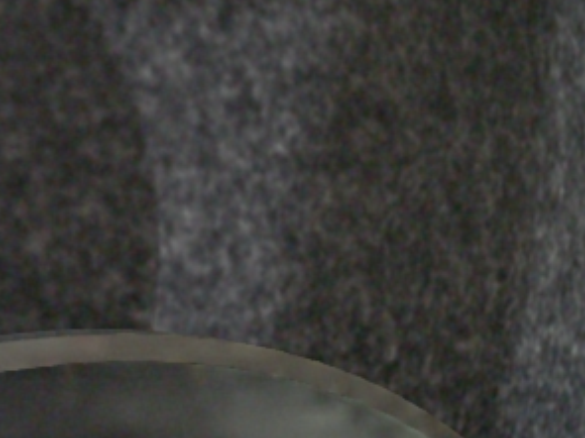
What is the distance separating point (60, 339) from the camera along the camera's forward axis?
72 millimetres

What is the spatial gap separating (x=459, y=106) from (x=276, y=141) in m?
0.116

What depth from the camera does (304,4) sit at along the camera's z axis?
31.0 cm

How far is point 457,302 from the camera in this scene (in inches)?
14.32

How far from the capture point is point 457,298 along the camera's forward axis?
36.4cm

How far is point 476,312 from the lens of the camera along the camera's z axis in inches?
14.68

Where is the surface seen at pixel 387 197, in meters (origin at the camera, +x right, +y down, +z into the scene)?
(0.042, -0.008, 0.337)

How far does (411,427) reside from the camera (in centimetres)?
10.8

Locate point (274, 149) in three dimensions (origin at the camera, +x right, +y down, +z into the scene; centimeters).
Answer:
(-1.2, -3.0, 29.6)

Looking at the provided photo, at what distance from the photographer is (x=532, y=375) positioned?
399 mm

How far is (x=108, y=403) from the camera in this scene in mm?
86

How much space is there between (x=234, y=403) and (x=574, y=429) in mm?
380

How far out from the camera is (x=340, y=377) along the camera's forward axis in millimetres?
99

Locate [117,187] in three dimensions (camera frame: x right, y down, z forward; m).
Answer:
(-0.072, -0.013, 0.246)

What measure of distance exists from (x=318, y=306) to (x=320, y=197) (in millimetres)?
52
